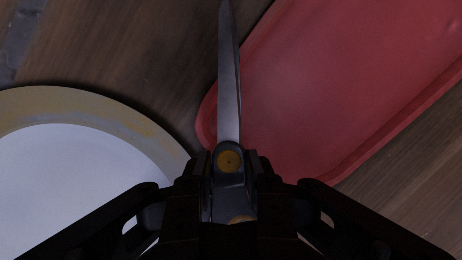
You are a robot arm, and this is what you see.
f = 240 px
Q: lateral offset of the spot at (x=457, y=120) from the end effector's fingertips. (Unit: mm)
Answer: 200 mm right
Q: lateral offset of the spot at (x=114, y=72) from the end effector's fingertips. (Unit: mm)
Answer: 92 mm left
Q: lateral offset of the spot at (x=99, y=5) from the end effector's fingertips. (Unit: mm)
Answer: 95 mm left
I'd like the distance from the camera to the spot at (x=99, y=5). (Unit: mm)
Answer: About 177 mm
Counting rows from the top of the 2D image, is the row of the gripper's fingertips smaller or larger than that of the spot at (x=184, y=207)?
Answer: Smaller
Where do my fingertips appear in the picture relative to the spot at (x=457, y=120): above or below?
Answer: Below
